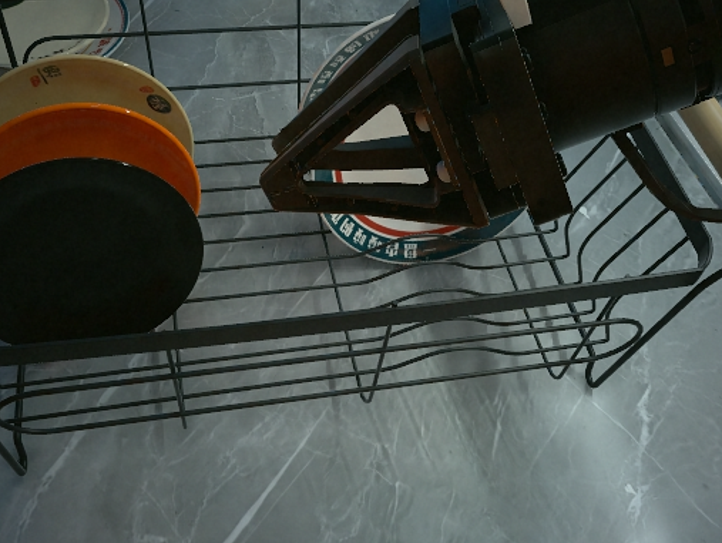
Q: So how far away from us is the black dish rack at (543, 292) in this picture?
1) 416 millimeters
2) 267 millimeters
A: 1
Q: So how far away from us is the spot at (373, 342) in this picture?
1) 325 millimeters
2) 571 millimeters
A: 2
Q: So how far away from us is the spot at (459, 482) in this picture?
1) 238 millimeters
2) 510 millimeters
A: 2
